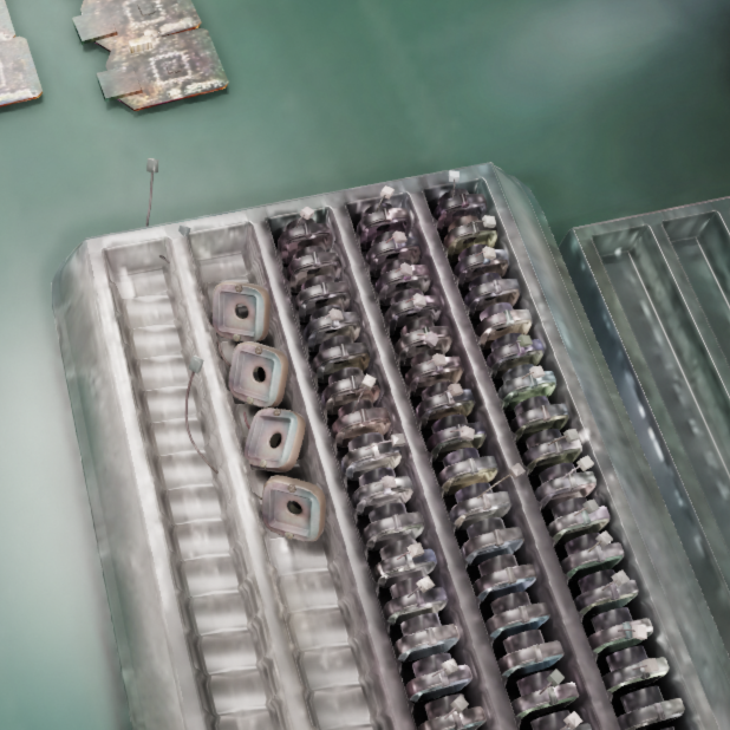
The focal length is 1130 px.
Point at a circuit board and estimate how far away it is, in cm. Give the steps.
Position in the image: (167, 75)
Edge pixels: (99, 84), (217, 54)
Apparent size = sqrt((217 - 99)^2 + (84 - 54)^2) = 122 px
True size ≈ 6.2 cm
Distance from the camera = focal length * true size / apparent size = 1130 * 6.2 / 122 = 57.4 cm
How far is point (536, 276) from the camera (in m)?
0.475
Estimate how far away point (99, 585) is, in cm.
45.4
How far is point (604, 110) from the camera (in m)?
0.577
